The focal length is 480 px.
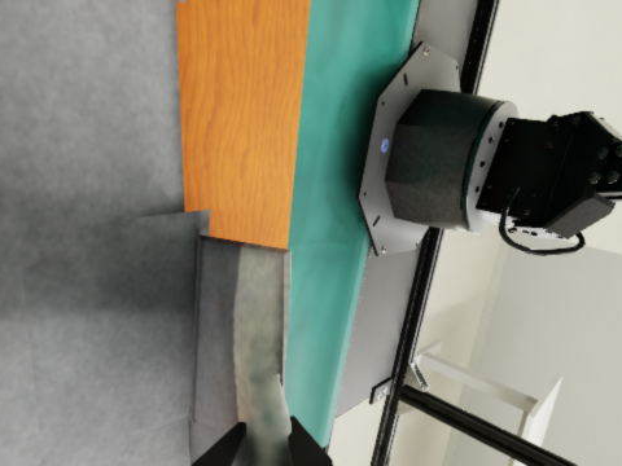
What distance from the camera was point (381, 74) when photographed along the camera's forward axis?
0.43 m

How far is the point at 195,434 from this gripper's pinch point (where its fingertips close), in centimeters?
5.7

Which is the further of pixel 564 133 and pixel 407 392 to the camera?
pixel 407 392

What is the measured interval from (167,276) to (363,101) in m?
0.31

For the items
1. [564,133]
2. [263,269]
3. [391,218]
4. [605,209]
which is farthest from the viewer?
[391,218]

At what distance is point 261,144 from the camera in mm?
218

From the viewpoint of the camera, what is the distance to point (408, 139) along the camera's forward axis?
431 millimetres

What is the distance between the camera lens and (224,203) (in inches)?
8.22

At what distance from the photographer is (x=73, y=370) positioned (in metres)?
0.16

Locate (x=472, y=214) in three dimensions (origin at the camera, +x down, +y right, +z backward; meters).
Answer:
(-0.017, 0.142, -0.432)

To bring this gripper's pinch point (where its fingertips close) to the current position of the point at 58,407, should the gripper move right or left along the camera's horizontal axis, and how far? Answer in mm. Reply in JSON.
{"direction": "left", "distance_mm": 72}

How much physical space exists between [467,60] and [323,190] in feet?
0.97

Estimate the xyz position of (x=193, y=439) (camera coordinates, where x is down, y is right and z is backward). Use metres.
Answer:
(0.090, -0.051, -0.205)

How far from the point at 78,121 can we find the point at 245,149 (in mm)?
80

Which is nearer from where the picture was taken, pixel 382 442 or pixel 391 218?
pixel 391 218

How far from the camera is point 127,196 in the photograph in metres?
0.16

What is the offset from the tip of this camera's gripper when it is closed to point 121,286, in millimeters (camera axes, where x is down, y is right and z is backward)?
(-51, -52, -4)

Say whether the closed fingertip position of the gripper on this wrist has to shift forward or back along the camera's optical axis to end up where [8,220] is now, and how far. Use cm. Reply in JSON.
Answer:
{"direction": "back", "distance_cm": 2.7}

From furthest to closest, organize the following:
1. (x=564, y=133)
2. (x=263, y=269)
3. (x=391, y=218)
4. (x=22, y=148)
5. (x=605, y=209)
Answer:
(x=391, y=218), (x=564, y=133), (x=605, y=209), (x=263, y=269), (x=22, y=148)

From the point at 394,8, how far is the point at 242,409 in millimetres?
375

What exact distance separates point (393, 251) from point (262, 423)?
0.38 meters

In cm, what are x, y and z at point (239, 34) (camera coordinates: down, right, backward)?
(-8.0, -2.9, -19.1)

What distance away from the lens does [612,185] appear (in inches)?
13.82

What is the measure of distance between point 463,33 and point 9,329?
1.876 ft

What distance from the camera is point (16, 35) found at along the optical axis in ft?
0.41

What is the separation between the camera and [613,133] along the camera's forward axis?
0.37 metres

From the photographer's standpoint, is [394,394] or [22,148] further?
[394,394]
